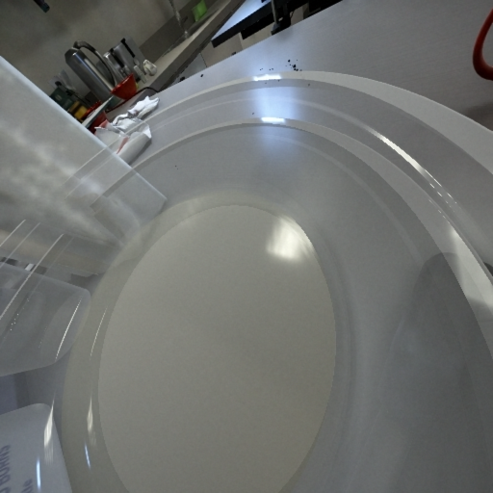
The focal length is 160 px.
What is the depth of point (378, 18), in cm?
21.7
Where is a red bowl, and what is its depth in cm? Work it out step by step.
Position in the image: (131, 87)
Edge pixels: (116, 97), (135, 81)
Apparent span = √((135 - 116)² + (97 - 81)²) = 25 px
Physical span ≈ 13.3 cm
Depth = focal length × physical span / apparent span = 160 × 13.3 / 25 = 85.1 cm
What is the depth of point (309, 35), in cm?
28.6
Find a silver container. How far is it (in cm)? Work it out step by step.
Position in the image: (82, 64)
Edge pixels: (83, 83), (107, 62)
Apparent span = √((107 - 83)² + (83 - 62)²) = 32 px
Physical span ≈ 18.4 cm
Depth = focal length × physical span / apparent span = 160 × 18.4 / 32 = 92.0 cm
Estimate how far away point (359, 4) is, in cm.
26.1
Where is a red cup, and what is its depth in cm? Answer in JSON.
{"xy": [480, 61], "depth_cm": 9.8}
